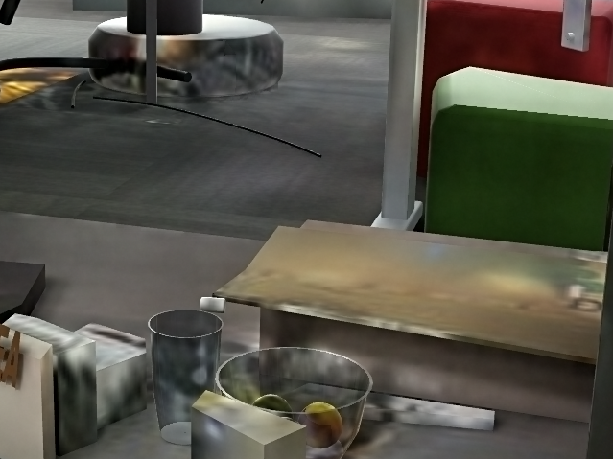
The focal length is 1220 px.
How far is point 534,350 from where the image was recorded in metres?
1.064

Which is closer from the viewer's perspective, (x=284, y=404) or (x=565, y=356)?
(x=565, y=356)

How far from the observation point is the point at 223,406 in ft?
3.428

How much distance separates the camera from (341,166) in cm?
272.4

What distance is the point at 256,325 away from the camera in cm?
140.7

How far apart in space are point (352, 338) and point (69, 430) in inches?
11.98

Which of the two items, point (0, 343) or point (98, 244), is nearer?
point (0, 343)

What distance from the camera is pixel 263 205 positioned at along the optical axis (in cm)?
241.5

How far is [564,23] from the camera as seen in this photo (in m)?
0.722

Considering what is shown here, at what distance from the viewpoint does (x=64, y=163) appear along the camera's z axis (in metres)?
2.673

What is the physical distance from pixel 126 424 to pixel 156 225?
113.0 cm

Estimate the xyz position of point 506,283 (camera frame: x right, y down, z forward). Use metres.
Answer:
(0.197, 0.053, 1.218)

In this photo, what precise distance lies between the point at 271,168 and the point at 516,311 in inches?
62.31

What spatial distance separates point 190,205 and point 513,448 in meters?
1.344

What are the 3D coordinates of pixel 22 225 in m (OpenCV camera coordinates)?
(-0.405, -0.005, 1.729)

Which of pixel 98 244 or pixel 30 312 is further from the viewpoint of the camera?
pixel 98 244

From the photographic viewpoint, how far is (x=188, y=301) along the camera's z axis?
147.1 cm
